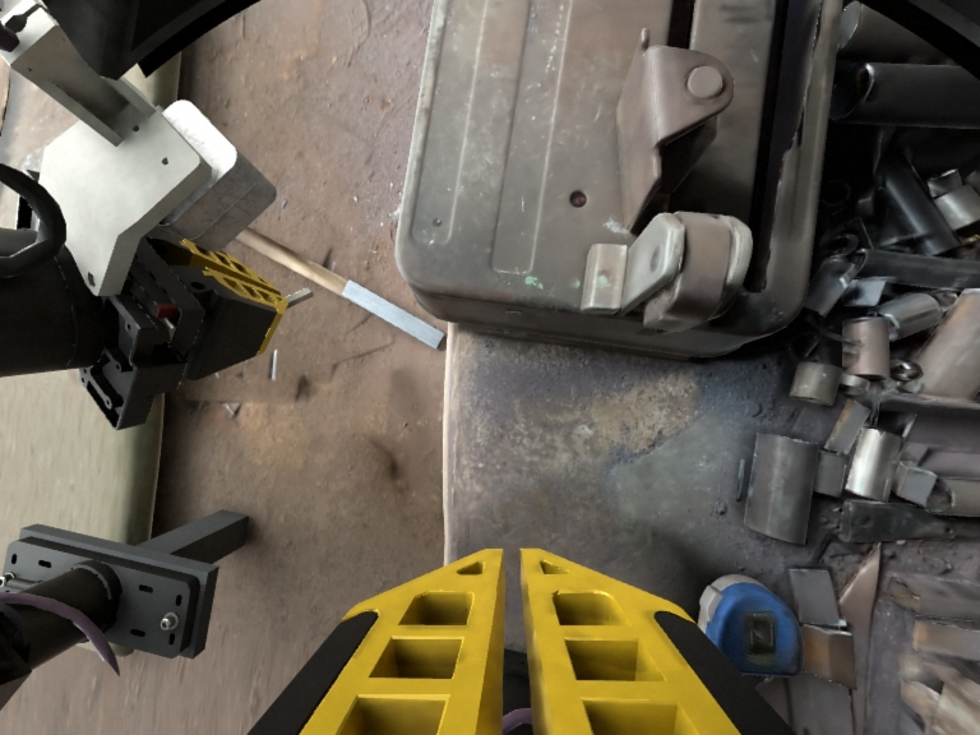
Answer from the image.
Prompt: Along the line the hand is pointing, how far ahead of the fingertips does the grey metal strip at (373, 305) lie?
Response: 387 mm

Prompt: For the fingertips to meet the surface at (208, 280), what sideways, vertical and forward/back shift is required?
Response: left 150 mm, up 68 mm and forward 100 mm

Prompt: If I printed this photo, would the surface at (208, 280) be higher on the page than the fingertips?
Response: yes

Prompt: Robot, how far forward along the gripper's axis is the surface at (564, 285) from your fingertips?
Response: 163 mm

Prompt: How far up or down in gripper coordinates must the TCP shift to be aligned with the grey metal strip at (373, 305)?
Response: up 28 mm

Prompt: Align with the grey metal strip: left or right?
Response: left

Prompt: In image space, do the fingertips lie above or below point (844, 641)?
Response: above

